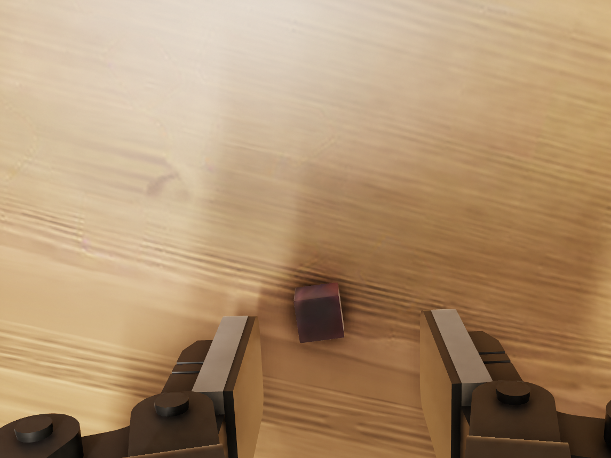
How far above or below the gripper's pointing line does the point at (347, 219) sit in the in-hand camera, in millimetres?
Up: 21 millimetres.
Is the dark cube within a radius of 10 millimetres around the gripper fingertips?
No.
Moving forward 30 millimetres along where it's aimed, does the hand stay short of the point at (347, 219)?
Yes.
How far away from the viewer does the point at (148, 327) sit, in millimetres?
194 millimetres.
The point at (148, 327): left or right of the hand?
Left.
